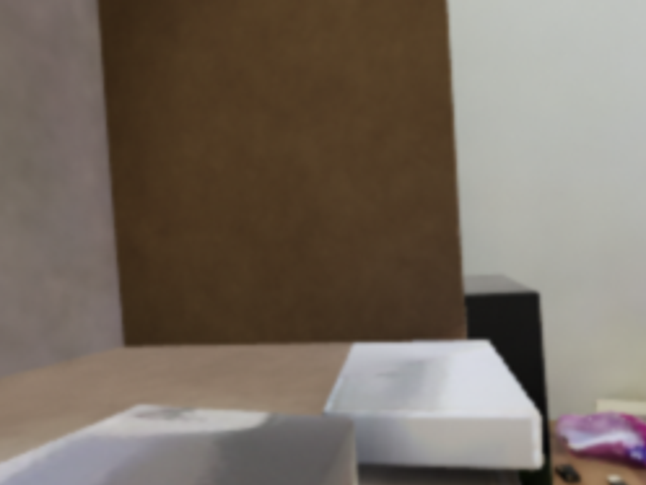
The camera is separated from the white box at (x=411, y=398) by 62 millimetres.
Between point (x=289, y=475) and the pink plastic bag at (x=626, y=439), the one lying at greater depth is the pink plastic bag at (x=626, y=439).
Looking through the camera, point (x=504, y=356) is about 307 millimetres away.
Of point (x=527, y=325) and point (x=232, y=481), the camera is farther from point (x=527, y=325).
